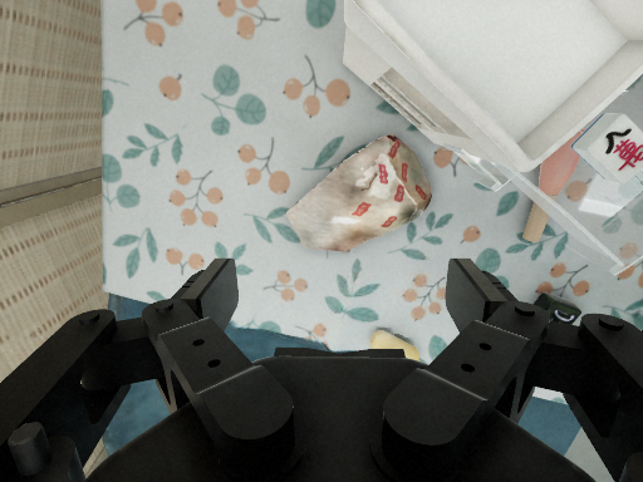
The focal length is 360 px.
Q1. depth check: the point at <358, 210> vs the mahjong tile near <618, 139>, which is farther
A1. the point at <358, 210>

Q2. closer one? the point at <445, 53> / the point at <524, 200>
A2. the point at <445, 53>

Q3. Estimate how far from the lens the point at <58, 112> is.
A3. 22.5 in

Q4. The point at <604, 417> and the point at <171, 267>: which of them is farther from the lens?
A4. the point at <171, 267>

